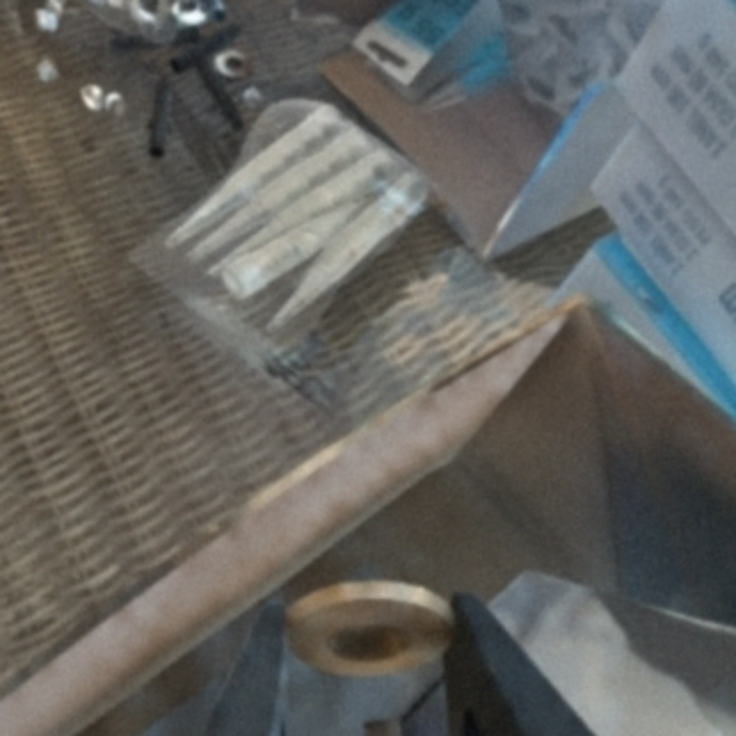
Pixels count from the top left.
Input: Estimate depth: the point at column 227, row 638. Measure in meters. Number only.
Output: 0.201
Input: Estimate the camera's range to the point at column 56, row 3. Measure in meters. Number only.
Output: 0.437
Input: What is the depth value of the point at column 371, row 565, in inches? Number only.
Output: 8.9
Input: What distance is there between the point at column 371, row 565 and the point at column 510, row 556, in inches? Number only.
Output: 2.0
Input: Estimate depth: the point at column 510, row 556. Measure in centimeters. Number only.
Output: 23.9
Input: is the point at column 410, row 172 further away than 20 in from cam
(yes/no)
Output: no
